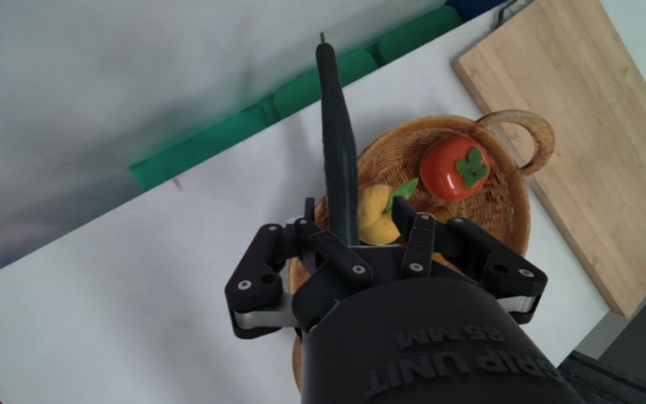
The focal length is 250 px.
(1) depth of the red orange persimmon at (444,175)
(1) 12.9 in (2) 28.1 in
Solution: 1
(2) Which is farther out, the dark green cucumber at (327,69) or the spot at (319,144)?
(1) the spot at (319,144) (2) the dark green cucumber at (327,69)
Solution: 1
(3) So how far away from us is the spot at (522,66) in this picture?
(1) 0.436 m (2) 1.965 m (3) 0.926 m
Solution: 1
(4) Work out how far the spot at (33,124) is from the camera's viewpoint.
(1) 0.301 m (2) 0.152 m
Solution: 1
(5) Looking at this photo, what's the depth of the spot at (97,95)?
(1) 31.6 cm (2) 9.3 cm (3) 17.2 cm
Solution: 1
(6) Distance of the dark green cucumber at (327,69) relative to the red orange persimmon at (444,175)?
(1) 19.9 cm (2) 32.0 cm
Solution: 1
